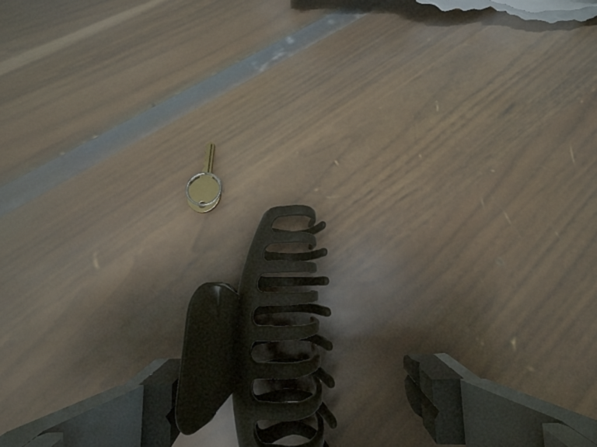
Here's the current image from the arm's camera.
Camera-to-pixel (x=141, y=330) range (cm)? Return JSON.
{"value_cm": 10.1}

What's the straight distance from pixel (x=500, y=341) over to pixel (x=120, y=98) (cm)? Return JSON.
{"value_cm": 26.1}

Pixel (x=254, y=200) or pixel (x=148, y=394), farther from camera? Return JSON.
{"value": "pixel (x=254, y=200)"}

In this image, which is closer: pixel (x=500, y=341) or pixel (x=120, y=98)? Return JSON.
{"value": "pixel (x=500, y=341)"}

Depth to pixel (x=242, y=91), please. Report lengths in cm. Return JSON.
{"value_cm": 14.2}

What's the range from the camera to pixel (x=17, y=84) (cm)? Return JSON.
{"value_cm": 13.9}

